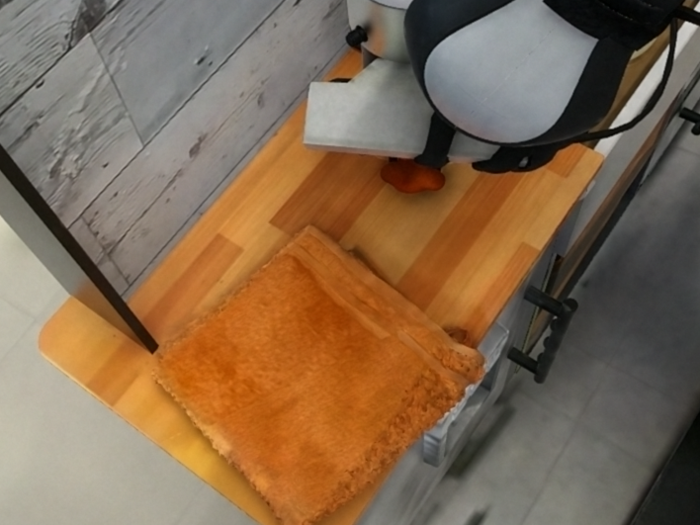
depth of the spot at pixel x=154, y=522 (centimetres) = 113
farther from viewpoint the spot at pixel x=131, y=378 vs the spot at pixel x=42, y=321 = spot at pixel x=42, y=321
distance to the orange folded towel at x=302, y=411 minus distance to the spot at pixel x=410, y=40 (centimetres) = 21
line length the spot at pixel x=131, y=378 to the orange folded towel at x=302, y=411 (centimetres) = 14
